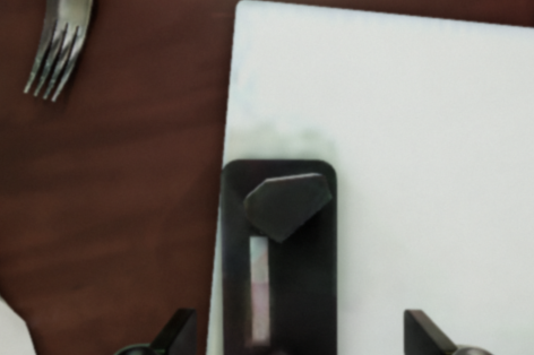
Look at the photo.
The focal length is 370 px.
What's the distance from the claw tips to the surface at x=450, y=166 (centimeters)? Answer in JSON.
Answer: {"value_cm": 12.1}
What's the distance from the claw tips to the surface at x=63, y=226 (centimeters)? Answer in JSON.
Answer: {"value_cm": 14.7}
